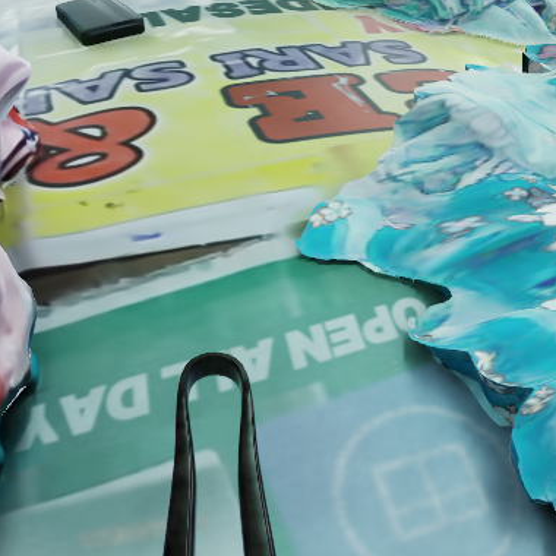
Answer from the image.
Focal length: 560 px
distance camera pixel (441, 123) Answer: I'd say 29.3 centimeters.
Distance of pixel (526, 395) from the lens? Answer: 19.9 centimeters, roughly.
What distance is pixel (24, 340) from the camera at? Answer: Close to 19.7 centimeters.
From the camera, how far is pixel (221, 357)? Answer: Its depth is about 13.3 centimeters.
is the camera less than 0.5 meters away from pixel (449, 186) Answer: yes
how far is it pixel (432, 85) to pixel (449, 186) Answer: The distance is about 5.7 centimeters.
